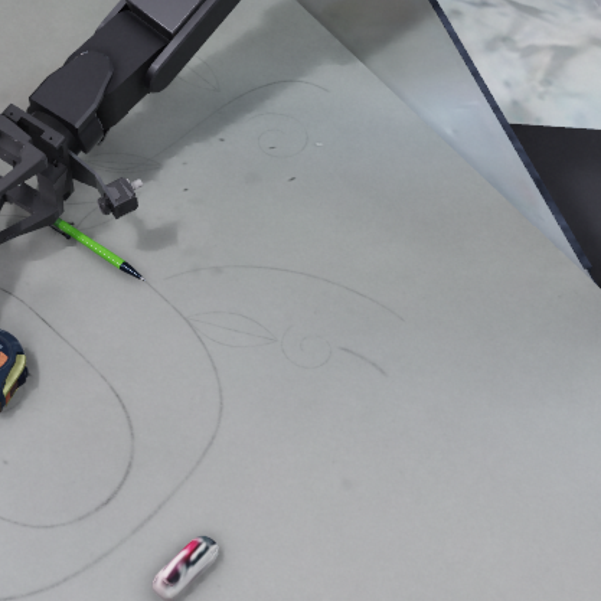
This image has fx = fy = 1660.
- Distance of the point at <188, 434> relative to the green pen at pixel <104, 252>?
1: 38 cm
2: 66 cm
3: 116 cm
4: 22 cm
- 4: 22 cm
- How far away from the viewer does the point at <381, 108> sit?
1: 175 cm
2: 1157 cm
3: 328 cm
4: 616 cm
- 1: 175 cm
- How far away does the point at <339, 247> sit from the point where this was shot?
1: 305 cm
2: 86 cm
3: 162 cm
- 3: 162 cm
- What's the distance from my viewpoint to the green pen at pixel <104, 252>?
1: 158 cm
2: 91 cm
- 1: 158 cm
